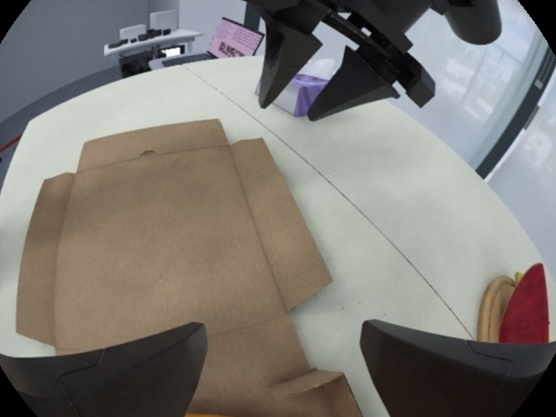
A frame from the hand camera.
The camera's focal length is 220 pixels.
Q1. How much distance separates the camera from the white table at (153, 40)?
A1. approx. 43.1 inches

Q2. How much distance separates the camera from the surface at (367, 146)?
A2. approx. 11.1 inches

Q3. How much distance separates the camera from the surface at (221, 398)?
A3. approx. 3.6 inches

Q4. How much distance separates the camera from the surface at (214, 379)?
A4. approx. 3.8 inches

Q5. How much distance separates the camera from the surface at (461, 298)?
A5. approx. 6.1 inches

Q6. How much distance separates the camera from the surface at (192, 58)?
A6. approx. 29.3 inches

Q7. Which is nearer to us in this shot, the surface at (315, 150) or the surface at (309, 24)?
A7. the surface at (309, 24)

